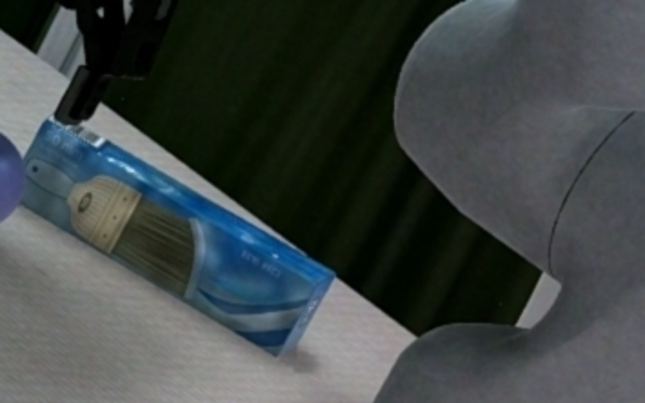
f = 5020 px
Q: Report the depth value at the long blue package at column 79, row 166. I need it in m.
A: 3.12
Q: Based on this photo, what's the distance between pixel column 558, row 344 and pixel column 635, row 344 (m)?
A: 0.04
Q: does the camera sit more than 1 m from pixel column 558, row 344
Yes or no?
A: Yes
Q: Give me the range from the camera to pixel column 611, row 273. I need it in m.
A: 2.34
Q: More than 0.9 m between the camera and pixel column 593, row 11? Yes or no?
A: Yes
Q: Give me the depth of pixel column 635, row 344. I need it in m.
A: 2.34
